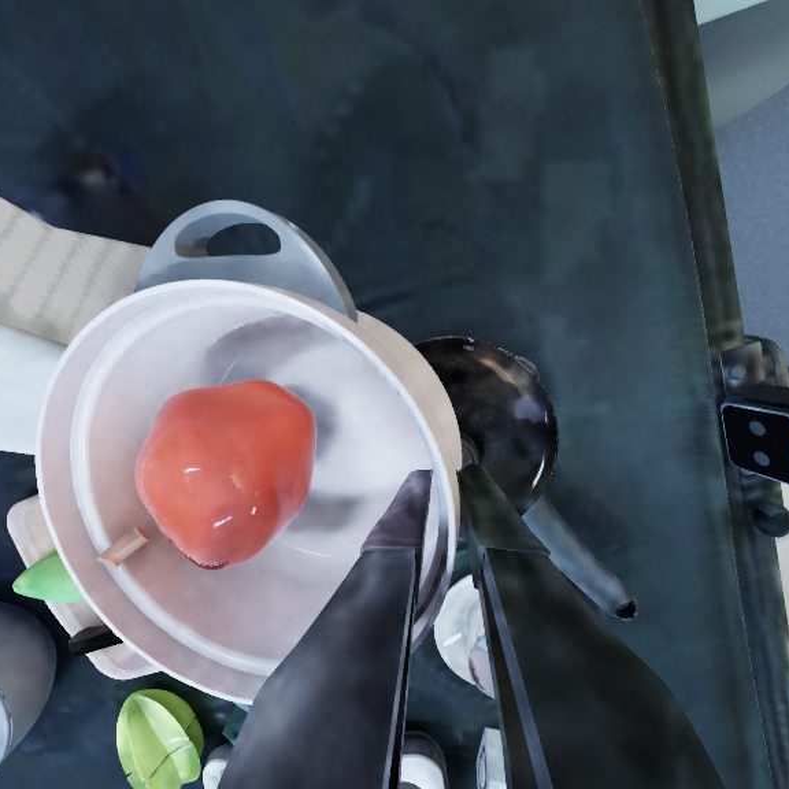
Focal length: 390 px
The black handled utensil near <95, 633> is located 31 centimetres from the end effector's fingertips.
